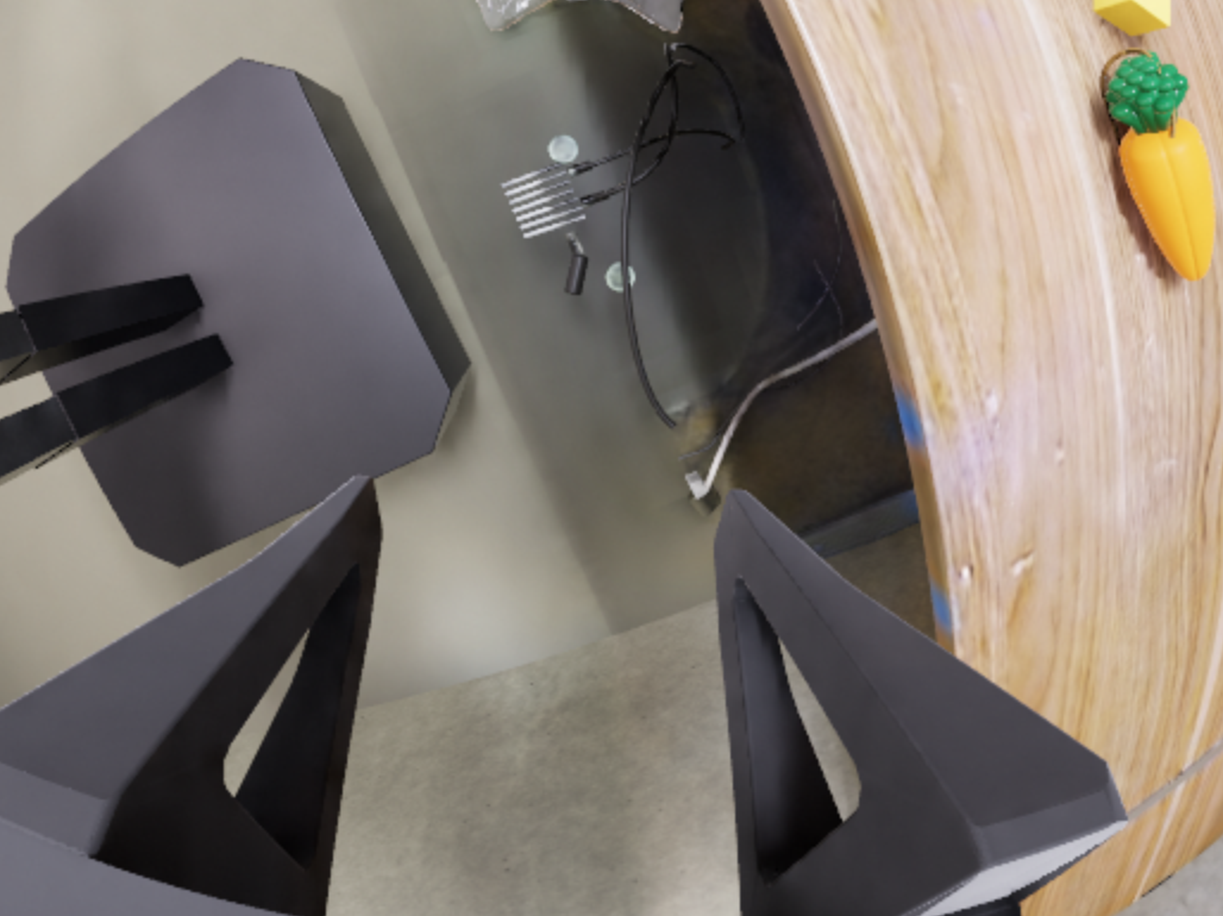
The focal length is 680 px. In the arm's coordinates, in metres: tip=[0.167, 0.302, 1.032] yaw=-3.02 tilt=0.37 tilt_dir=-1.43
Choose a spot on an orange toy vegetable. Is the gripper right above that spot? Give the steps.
Orange toy vegetable: at (1188, 212)
Spot straight below the gripper: (556, 260)
Error right in the picture ≈ 0.254 m
Error up in the picture ≈ 0.086 m
Picture right, in the arm's axes = (cos(yaw), sin(yaw)) = (cos(-3.02), sin(-3.02)) = (-0.993, -0.121)
Picture up, in the arm's axes = (-sin(yaw), cos(yaw)) = (0.121, -0.993)
Move = error right × picture right + error up × picture up = 0.254 × (-0.993, -0.121) + 0.086 × (0.121, -0.993) = (-0.242, -0.116) m
Target = tip + move = (0.167, 0.302) + (-0.242, -0.116) = (-0.075, 0.186) m
Distance to move = √((-0.242)² + (-0.116)²) = 0.268 m
Lined up (within 0.02 m)? 0.268 ≥ 0.02, so no
